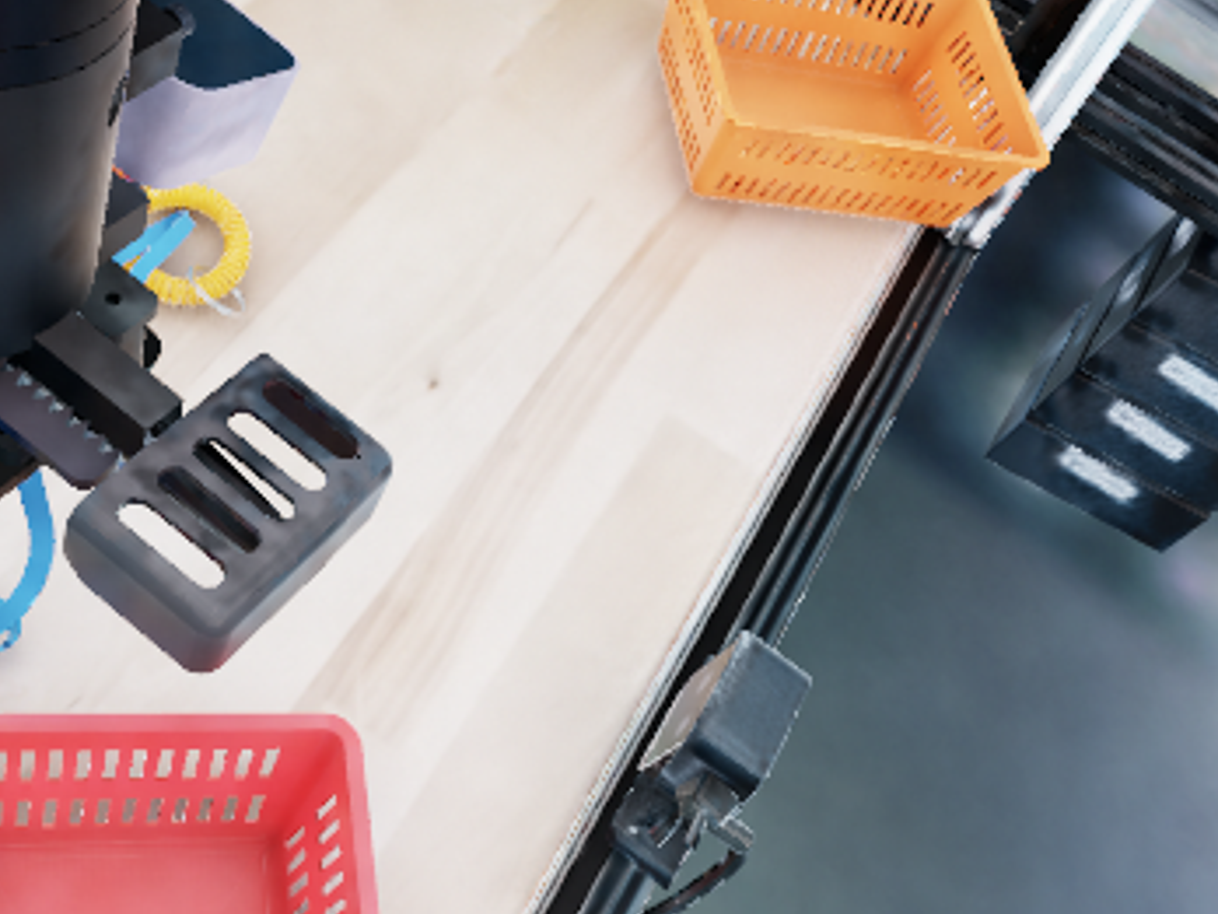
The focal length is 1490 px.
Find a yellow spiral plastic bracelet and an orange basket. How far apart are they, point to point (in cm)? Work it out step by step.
Yellow spiral plastic bracelet: pixel (190, 194), depth ≈ 53.7 cm
Orange basket: pixel (803, 134), depth ≈ 58.2 cm
Gap across the image ≈ 23.2 cm
Depth gap = 58.2 - 53.7 = 4.5 cm
Distance = √(gap across the image² + depth gap²) = √(23.2² + 4.5²) = 23.6 cm
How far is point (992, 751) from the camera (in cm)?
156.7
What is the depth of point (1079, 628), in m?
1.69
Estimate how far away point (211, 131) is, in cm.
28.4
